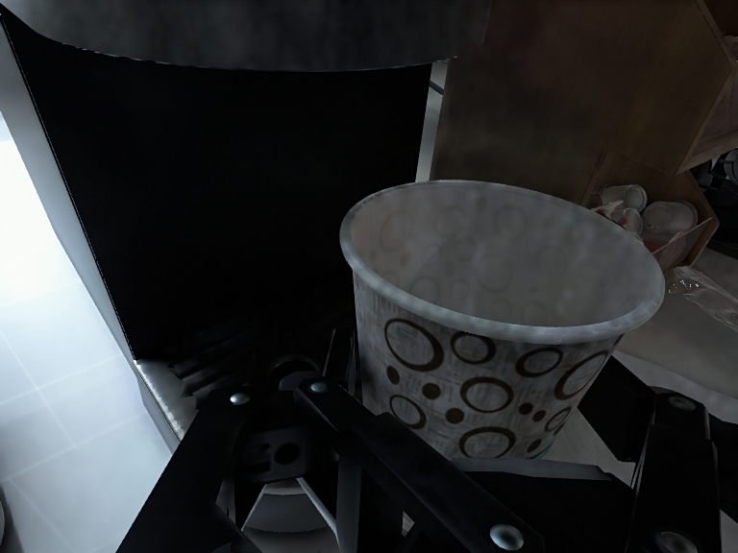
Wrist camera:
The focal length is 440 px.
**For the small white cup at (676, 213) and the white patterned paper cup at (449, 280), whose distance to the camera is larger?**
the small white cup

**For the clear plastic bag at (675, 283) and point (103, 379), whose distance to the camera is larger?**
the clear plastic bag at (675, 283)

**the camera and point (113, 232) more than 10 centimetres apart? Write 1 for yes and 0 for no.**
1

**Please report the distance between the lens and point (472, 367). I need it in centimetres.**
approx. 10.3 centimetres

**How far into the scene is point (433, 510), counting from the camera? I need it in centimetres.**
approx. 7.0 centimetres

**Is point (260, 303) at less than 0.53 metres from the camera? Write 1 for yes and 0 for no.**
1

